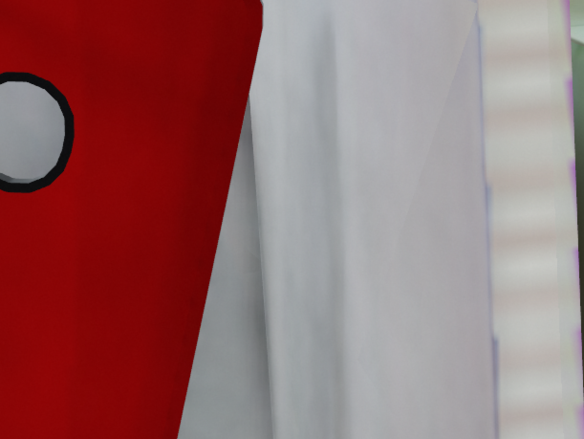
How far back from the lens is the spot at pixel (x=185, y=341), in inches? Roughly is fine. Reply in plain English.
The depth is 10 in.
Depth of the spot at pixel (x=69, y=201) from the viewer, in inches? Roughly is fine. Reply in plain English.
The depth is 9 in.
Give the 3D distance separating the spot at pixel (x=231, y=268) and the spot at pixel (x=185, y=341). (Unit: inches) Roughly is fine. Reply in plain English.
That's roughly 5 in.
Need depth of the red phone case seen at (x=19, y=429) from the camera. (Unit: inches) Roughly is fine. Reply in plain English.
Estimated at 10 in.
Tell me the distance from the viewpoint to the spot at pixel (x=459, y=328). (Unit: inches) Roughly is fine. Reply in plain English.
About 7 in.
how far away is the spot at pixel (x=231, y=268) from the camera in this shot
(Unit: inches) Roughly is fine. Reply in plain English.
14 in, roughly.
